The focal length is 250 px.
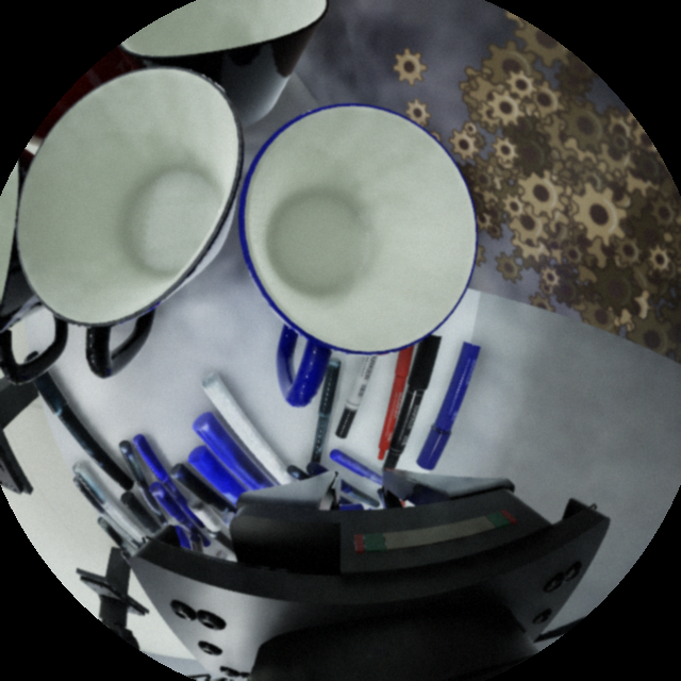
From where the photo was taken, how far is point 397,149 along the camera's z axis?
87 mm

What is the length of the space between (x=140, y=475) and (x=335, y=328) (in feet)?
0.667

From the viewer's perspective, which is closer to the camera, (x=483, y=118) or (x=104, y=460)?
(x=483, y=118)

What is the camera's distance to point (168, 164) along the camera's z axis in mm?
100

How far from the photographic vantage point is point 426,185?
0.099 m

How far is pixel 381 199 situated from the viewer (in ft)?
0.427

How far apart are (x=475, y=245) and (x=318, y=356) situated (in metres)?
0.081

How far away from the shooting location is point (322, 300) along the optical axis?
149 millimetres

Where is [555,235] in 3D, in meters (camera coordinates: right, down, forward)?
(0.081, -0.039, 0.065)

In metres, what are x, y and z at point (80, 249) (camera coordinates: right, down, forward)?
(-0.121, -0.042, 0.068)

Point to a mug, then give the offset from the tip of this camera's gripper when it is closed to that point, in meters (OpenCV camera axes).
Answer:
(346, 178), offset (-0.007, -0.167, 0.004)

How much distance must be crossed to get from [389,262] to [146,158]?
0.156m

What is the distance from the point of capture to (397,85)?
7.3 cm

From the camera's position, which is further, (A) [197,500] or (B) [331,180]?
(A) [197,500]

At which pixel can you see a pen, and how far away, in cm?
[233,455], 15.7 cm

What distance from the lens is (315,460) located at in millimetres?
194

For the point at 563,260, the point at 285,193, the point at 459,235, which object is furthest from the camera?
the point at 285,193

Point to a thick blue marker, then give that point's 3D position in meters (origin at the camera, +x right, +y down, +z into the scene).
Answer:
[427, 461], at (0.089, 0.124, 0.231)

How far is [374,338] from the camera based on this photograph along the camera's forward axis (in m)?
0.098

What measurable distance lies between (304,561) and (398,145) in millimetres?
143
